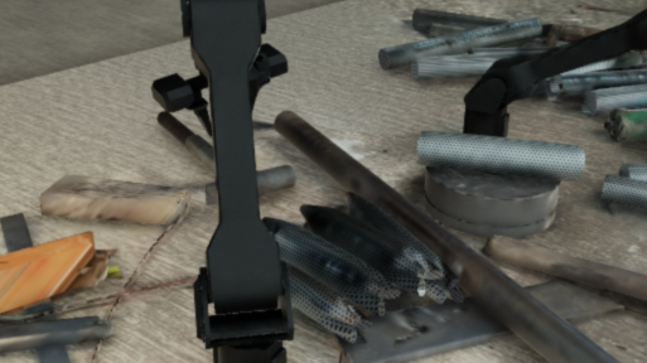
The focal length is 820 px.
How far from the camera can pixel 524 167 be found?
1104mm

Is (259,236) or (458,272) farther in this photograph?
(458,272)

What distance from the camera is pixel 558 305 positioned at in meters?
0.947

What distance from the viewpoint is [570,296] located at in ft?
3.160

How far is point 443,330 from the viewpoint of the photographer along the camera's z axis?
89.9cm

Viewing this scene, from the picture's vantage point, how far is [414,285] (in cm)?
90.4

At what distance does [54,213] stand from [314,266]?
0.402 meters

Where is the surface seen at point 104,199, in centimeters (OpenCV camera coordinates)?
(-29.9, 2.5, 110.6)

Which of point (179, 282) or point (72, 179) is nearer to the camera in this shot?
point (179, 282)

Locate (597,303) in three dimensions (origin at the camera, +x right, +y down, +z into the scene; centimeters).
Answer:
(31.4, 14.0, 95.3)

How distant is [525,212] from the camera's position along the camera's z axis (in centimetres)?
108.1

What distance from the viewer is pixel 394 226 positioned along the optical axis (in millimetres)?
1021

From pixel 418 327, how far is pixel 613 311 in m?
0.230

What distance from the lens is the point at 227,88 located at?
2.592 ft

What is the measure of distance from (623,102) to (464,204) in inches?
21.87

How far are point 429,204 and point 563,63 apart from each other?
1.074 feet

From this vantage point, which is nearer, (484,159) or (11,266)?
(11,266)
